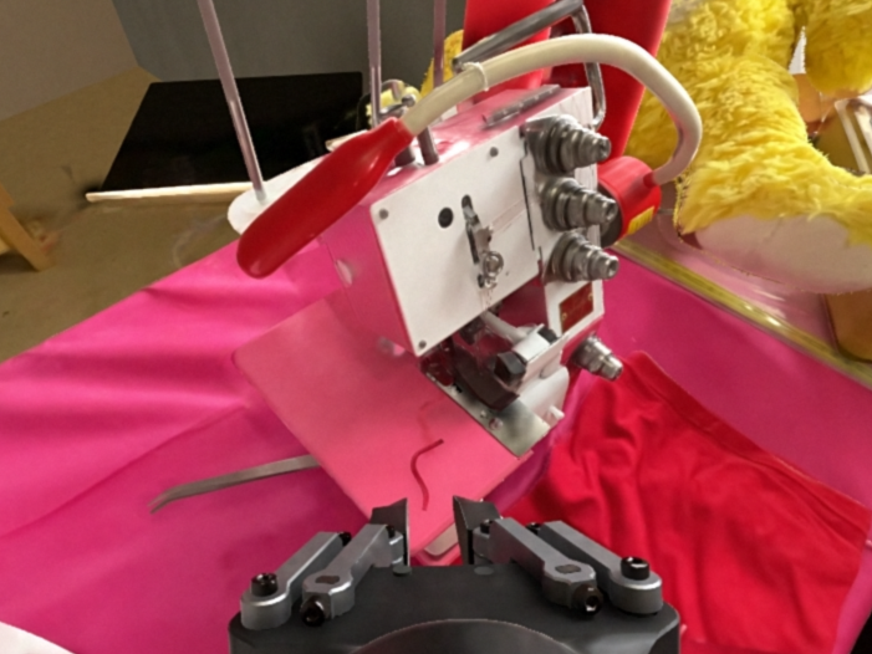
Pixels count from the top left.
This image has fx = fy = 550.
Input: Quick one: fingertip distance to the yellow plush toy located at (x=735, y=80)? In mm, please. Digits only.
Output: 407
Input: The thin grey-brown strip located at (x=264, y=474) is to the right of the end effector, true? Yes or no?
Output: no
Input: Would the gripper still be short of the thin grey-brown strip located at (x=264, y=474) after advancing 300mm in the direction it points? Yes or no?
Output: no
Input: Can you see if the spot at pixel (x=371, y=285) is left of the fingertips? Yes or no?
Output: yes
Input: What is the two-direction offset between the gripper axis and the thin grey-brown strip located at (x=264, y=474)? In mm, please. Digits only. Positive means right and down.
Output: (-105, 22)
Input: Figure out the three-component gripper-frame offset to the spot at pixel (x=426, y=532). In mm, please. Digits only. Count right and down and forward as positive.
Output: (-1, 22, 26)
